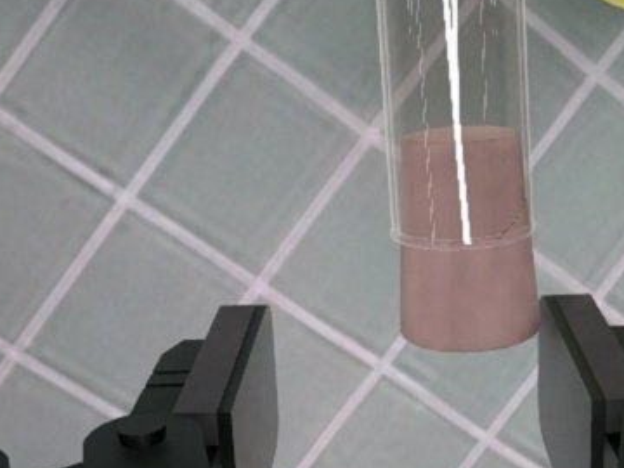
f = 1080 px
> The glass test tube at [465, 71] is how far from the camera, in centimetres? Digits only.
13.0
> If I'm looking through this camera, how far away is the spot at pixel [63, 158], in centimetres? Digits only.
25.9
> What is the depth value of the pinkish-beige stopper at [470, 297], in centimetres? Digits only.
13.7
> Find the depth of the spot at pixel [11, 196]. Measure in centimetres. Digits only.
26.0
> how far is the pinkish-beige stopper at [470, 297] from the glass test tube at [465, 71] in real life
Measure in centimetres. Digits only.
2.9
> Is the spot at pixel [137, 356] less than 20 cm from the camera?
no
> Compare the spot at pixel [51, 359] with the spot at pixel [491, 345]: which one is closer to the camera?
spot at pixel [491, 345]
> What depth does the camera see the spot at pixel [560, 231] at, in centimetres? Digits only.
27.9
